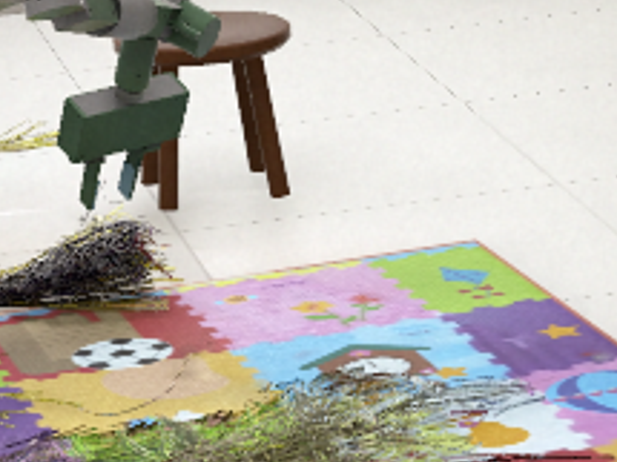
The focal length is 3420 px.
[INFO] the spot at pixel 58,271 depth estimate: 4.74 meters
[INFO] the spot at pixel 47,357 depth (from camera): 4.61 meters
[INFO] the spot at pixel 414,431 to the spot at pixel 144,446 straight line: 0.33 meters
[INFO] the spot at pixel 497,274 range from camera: 4.84 meters
